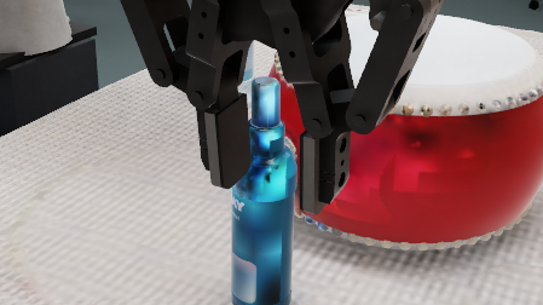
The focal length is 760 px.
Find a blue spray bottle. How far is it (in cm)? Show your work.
Pixel: (256, 287)
Opposite edges: (230, 217), (293, 220)
Size in the image = sqrt((293 - 230)^2 + (220 - 217)^2) = 63 px
True size: about 3.8 cm
Depth = focal length * true size / size in the image = 760 * 3.8 / 63 = 45.8 cm
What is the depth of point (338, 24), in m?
0.294
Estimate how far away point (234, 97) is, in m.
0.320
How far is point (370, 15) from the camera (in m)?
0.268
